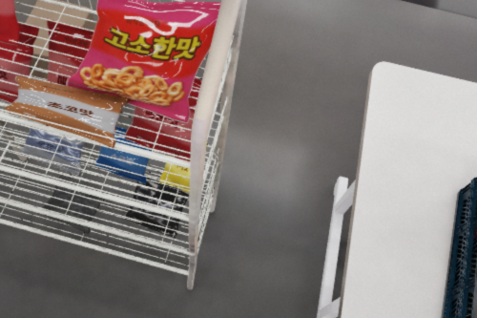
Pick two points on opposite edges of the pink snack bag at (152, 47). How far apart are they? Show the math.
True span ≈ 18.1 cm
Opposite edges: (94, 30), (202, 62)
Span in the image = √((202 - 94)² + (62 - 30)²) = 113 px
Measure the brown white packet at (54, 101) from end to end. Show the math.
True span ≈ 18.0 cm
Opposite edges: (18, 92), (118, 117)
Span in the image = √((118 - 18)² + (117 - 92)²) = 103 px
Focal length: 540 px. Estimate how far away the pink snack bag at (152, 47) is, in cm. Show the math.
Distance from the camera = focal length · true span / span in the image = 540 · 18.1 / 113 = 86.5 cm
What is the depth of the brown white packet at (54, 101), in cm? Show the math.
Distance from the camera = focal length · true span / span in the image = 540 · 18.0 / 103 = 94.4 cm
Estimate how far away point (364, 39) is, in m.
2.176
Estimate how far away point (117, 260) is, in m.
1.700
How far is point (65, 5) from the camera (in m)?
1.030
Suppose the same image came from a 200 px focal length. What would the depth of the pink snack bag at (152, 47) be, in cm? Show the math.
Distance from the camera = focal length · true span / span in the image = 200 · 18.1 / 113 = 32.0 cm
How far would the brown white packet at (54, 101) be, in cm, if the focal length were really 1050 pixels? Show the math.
Distance from the camera = focal length · true span / span in the image = 1050 · 18.0 / 103 = 183.5 cm
